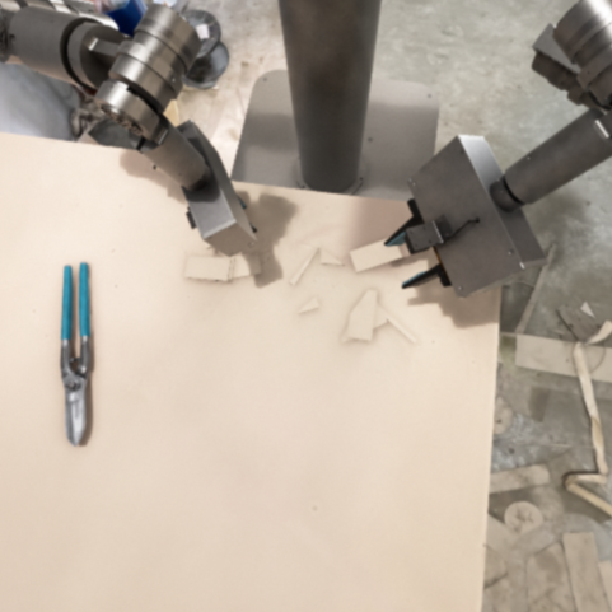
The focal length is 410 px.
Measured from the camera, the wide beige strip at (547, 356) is 1.351 meters away.
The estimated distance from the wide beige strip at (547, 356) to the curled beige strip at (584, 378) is 0.120 meters.
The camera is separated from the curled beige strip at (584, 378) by 1.325 meters.
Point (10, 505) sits 0.593 meters from the camera.
